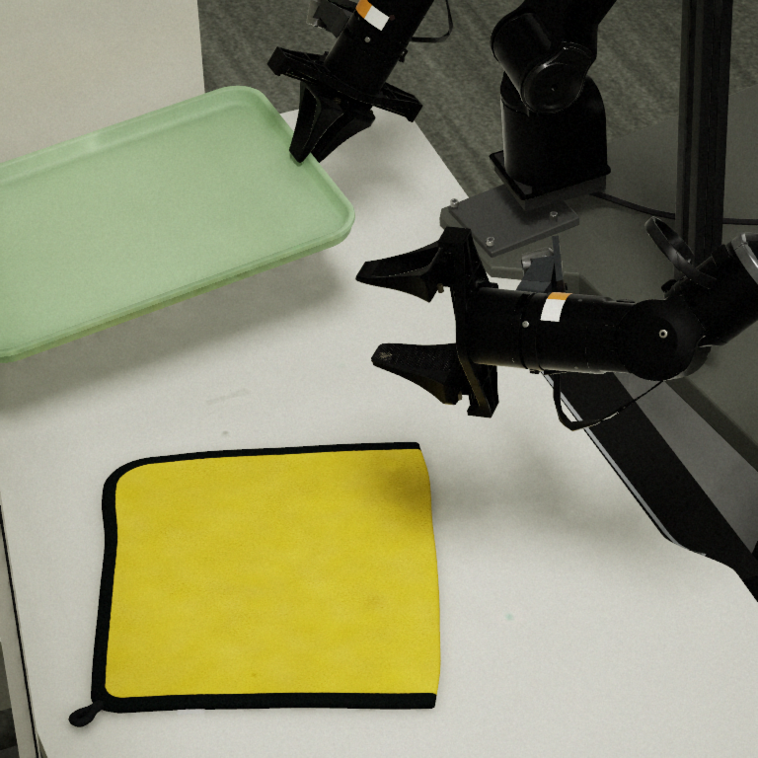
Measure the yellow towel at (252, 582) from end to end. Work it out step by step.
True size ≈ 28.4 cm
Edge pixels: (99, 591), (438, 573)
Size in pixels = √((438 − 99)² + (591 − 573)²) = 339 px
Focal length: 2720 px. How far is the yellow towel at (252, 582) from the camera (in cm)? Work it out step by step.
Distance = focal length × true size ÷ size in pixels = 2720 × 28.4 ÷ 339 = 227.9 cm
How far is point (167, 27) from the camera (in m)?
2.70
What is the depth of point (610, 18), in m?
4.29
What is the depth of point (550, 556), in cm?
230.4
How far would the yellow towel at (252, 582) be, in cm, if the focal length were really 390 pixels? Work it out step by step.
Distance = focal length × true size ÷ size in pixels = 390 × 28.4 ÷ 339 = 32.7 cm
